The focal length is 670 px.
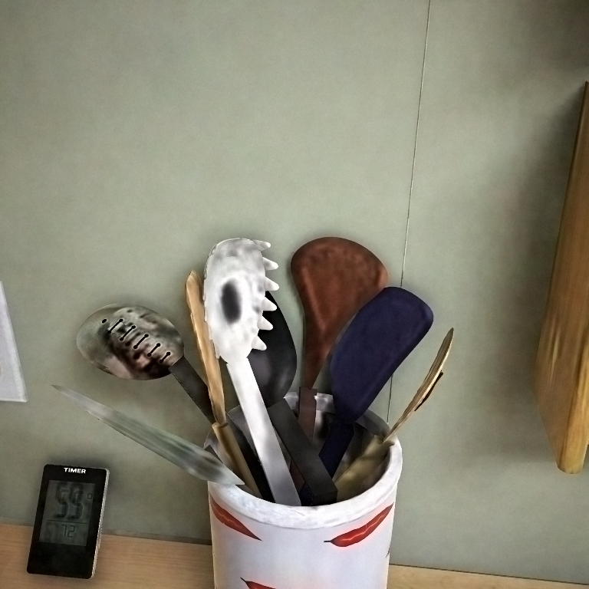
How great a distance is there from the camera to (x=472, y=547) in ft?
1.95

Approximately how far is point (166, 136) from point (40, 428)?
0.30 meters

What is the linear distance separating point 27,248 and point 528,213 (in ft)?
1.24

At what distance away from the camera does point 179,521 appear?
62.9 centimetres

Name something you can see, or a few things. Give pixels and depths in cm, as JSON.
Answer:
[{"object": "brown utensil", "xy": [343, 281], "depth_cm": 49.7}, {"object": "kitchen timer", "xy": [62, 497], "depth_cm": 59.1}, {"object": "grey flat utensil", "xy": [156, 441], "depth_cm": 39.7}, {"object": "wooden utensil", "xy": [364, 459], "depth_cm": 48.0}, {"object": "slotted spoon", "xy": [112, 336], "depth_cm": 48.9}, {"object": "navy utensil", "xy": [351, 374], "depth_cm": 50.8}]

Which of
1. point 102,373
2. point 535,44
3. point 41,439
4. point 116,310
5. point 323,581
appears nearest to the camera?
point 535,44

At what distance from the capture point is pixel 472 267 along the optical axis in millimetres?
482

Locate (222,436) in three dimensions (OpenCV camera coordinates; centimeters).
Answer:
(-5.0, 9.8, 46.0)

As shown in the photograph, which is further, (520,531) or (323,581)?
(520,531)

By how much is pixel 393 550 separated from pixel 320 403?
0.586 ft

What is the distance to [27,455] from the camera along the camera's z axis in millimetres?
618

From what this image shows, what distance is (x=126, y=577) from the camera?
1.929 feet

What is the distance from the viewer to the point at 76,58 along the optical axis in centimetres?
45.6

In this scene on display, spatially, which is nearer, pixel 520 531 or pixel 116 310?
pixel 116 310

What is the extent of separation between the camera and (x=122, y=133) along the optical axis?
0.47 m

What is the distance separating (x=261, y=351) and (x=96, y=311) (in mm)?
133

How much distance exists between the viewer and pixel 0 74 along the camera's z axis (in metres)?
0.47

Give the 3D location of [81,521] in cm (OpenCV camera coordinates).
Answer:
(-18.6, 19.9, 58.4)
